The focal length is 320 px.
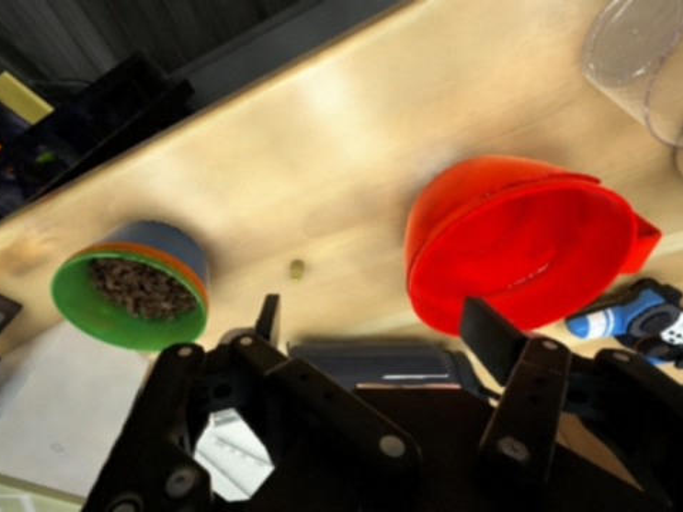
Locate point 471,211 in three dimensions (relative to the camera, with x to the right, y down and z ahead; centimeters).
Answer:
(7.1, -2.6, 19.2)

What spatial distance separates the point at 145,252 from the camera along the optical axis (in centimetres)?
22.1

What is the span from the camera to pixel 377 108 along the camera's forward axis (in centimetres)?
22.8

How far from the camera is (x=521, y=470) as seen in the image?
0.067 metres

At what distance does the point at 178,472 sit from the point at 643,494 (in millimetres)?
92

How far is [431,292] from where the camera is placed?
290 mm

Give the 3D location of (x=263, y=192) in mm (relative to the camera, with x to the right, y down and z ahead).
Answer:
(-66, -52, 260)

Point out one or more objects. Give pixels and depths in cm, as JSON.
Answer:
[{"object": "red container", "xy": [485, 232], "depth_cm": 25.5}, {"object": "multicolored bowl", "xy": [144, 249], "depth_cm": 22.3}, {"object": "green bowl", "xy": [80, 297], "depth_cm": 25.6}]

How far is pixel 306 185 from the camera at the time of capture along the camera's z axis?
0.853ft

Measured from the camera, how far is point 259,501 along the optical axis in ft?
0.201

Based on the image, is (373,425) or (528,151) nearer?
(373,425)

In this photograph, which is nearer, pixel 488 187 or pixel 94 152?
pixel 488 187

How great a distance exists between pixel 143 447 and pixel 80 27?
138.0cm

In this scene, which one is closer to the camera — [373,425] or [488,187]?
[373,425]

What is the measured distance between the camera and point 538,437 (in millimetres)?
74

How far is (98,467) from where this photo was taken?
11.76 inches

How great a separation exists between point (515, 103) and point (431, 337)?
0.871ft

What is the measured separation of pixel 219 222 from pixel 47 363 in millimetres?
231
